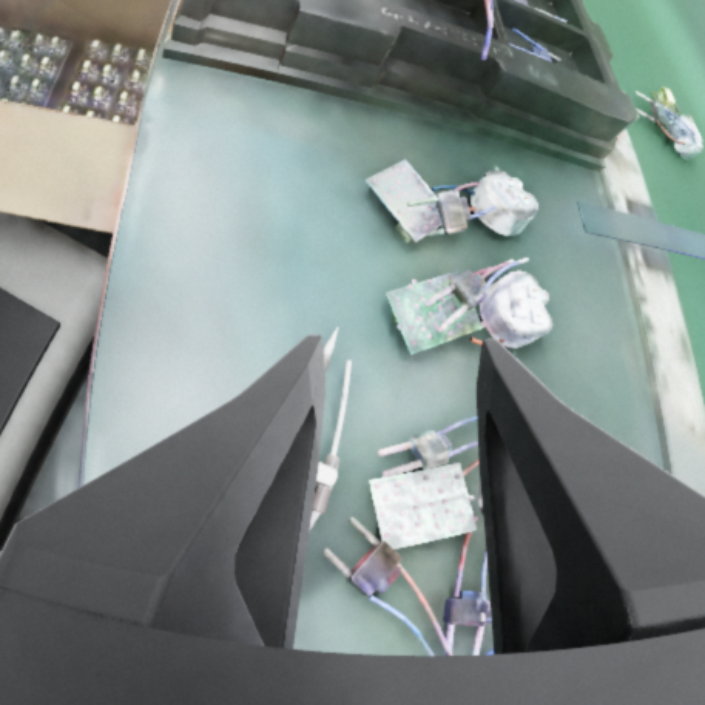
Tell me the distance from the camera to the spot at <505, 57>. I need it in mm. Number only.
345

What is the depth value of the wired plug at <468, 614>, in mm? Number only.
256

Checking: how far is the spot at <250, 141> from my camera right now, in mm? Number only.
309

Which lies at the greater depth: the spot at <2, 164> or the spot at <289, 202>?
spot at <2, 164>

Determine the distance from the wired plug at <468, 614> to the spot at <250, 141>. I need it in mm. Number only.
273

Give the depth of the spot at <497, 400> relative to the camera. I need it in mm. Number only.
95

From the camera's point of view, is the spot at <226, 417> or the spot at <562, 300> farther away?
spot at <562, 300>

